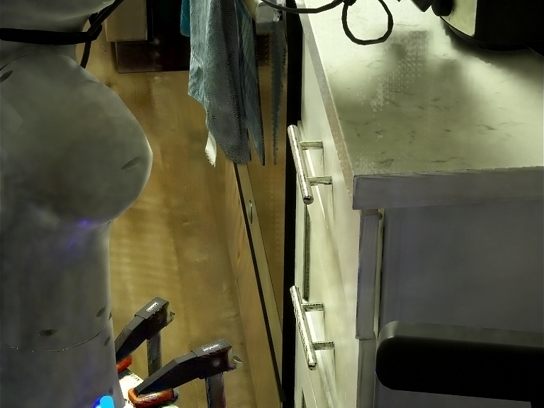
Input: please estimate depth for the surface at 478,384
A: 1.01 m B: 0.70 m
Output: A: 1.01 m
Input: Which of the surface at 25,156 or the grey blue towel at 233,57 is the shorter distance from the camera?
A: the surface at 25,156 B: the grey blue towel at 233,57
Output: A: the surface at 25,156
Input: What's the distance from my viewpoint to the surface at 44,19?
A: 1.50 m B: 0.70 m C: 3.21 m D: 6.87 m
Output: A: 1.50 m
Input: Not the pixel distance, the real one: how far is the surface at 194,230 from the surface at 518,40?
A: 0.72 m B: 1.45 m
Output: B: 1.45 m
Input: Please report the distance between the lens and the surface at 518,40.
A: 4.21 m B: 2.04 m
Output: B: 2.04 m
Input: Depth to the surface at 194,230, please.
A: 15.28 m B: 7.23 m C: 1.62 m D: 3.42 m
Output: D: 3.42 m
